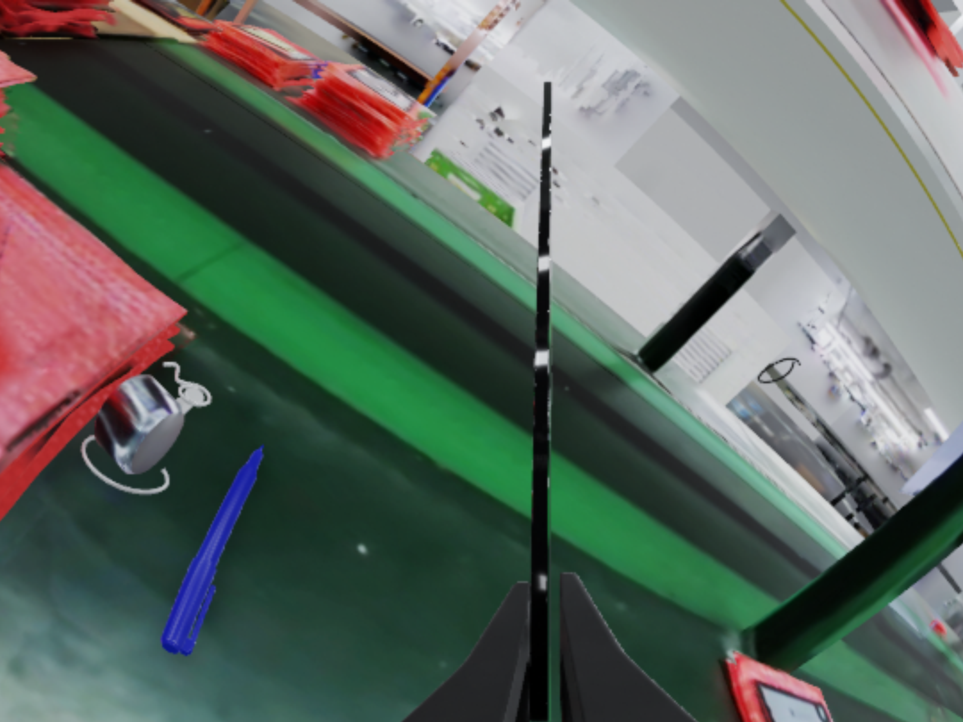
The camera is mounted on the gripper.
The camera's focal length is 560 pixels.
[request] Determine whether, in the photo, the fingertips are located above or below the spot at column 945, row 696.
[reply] Above.
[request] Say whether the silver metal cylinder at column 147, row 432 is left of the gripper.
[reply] Yes.
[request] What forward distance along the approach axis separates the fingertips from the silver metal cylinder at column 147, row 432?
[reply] 3.7 in.
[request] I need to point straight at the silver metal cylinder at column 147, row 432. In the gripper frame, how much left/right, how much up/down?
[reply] Left 7.0 in, down 0.4 in.
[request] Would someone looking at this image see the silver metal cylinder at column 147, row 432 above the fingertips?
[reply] Yes.
